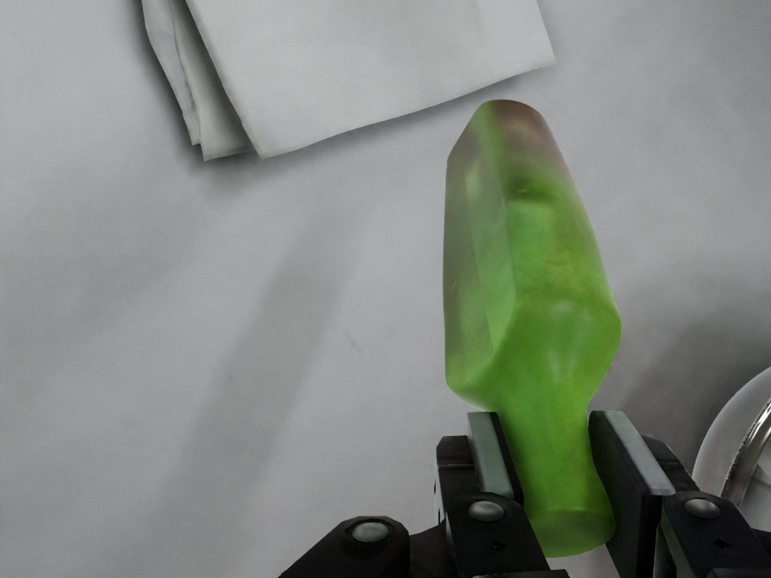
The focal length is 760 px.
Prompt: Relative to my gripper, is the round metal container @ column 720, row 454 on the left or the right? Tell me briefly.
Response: I'm going with right.

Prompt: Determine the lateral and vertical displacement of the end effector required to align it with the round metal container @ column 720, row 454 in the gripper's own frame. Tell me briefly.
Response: The gripper should go 0.11 m right and 0.07 m down.

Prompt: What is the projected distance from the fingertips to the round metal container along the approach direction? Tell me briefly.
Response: 0.14 m ahead.

